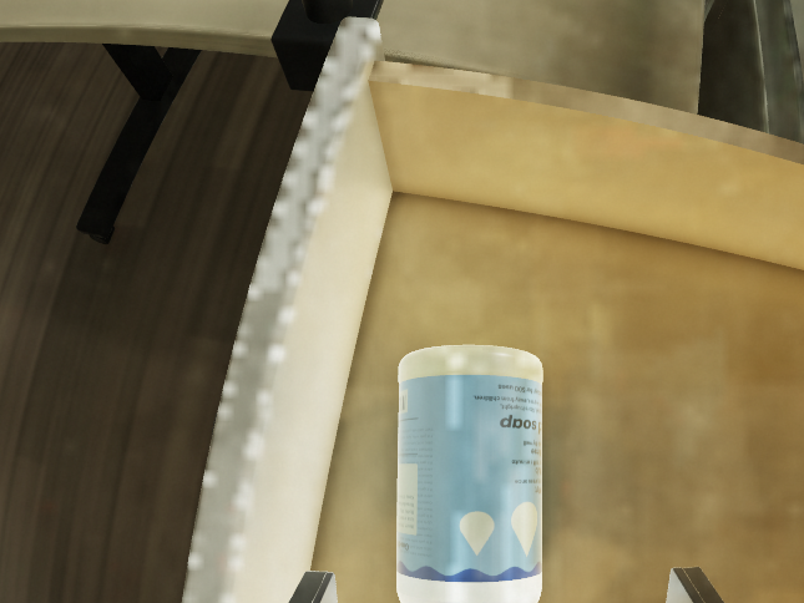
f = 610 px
**Say how far the tool tip is from the hand soap bottle at pixel x=486, y=430.
A: 0.061 m
B: 0.112 m**
B

**What lateral offset separates point x=570, y=430 from the gripper's fingertips?
A: 0.046 m to the left
B: 0.046 m to the right**
B

**Which vertical way does the arm shift, in its camera's picture, to aim straight at point x=545, y=20?
A: up
B: down**
A

**How far does the hand need to go straight ahead to be even with point x=545, y=20?
A: 0.292 m
B: 0.148 m
C: 0.075 m
D: 0.038 m**
A

**Does the TCP fall short of point x=570, y=430 after 0.3 m along its heading?
A: No
B: Yes**
A

**Left/right offset of point x=545, y=20 with respect to the end effector?
A: 0.048 m to the right
B: 0.048 m to the left**
A

